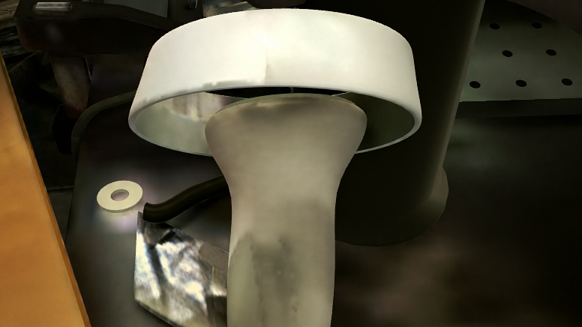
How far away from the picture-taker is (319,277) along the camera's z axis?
0.674 ft

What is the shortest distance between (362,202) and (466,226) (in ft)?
0.188

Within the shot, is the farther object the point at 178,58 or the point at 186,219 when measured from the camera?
the point at 186,219

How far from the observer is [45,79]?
1577 mm

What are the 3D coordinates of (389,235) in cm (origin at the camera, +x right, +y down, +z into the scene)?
(4.5, 3.3, 31.8)

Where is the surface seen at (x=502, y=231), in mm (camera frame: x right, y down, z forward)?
(100, 32, 329)

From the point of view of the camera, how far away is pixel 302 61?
17.7cm

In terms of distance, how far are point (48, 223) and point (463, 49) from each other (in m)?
0.166

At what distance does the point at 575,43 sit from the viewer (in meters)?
0.406

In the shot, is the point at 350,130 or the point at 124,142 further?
the point at 124,142

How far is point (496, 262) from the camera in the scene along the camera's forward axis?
317 mm

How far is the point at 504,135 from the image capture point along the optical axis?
1.230 ft

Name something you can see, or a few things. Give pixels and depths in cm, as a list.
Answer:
- controller (281, 134): 21.1 cm
- washer (109, 203): 32.6 cm

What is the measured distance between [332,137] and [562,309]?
152 millimetres

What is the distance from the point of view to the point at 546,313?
29.9cm

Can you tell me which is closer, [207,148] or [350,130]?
[350,130]

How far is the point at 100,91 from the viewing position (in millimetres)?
384

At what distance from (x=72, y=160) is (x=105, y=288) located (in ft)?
3.893
